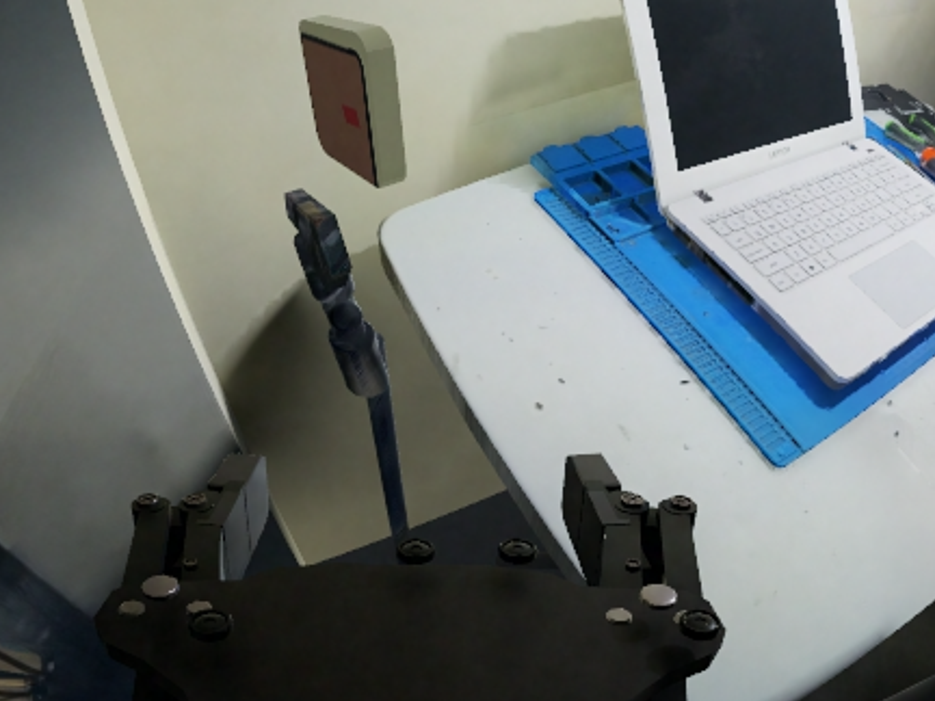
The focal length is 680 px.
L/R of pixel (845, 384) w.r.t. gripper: right
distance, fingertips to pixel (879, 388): 400 millimeters
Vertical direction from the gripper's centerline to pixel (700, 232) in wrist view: up
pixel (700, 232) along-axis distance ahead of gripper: 340 millimeters
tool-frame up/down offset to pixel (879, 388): down: 65 millimeters
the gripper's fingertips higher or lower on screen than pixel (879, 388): lower
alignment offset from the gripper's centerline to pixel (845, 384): right: 278 millimeters, down: 56 millimeters
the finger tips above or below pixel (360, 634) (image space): above
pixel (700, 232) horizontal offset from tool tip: right: 211 millimeters
